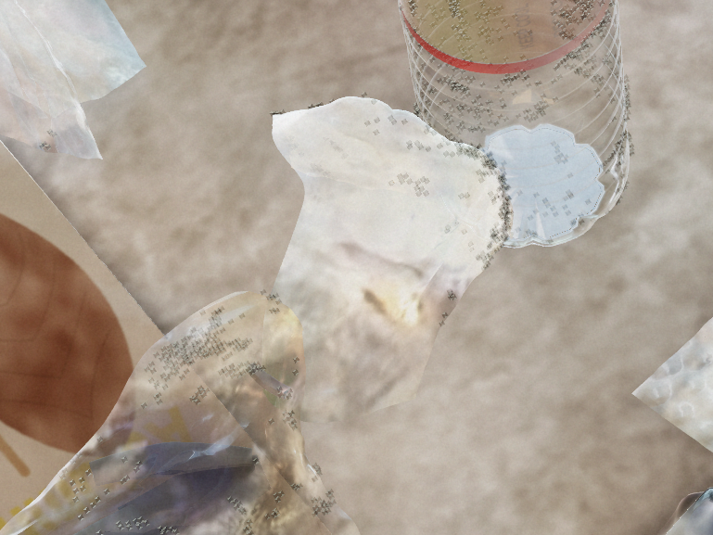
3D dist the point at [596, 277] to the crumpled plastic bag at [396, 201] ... 0.084 meters.
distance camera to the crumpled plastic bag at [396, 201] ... 1.051 meters.
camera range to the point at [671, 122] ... 1.134 meters.
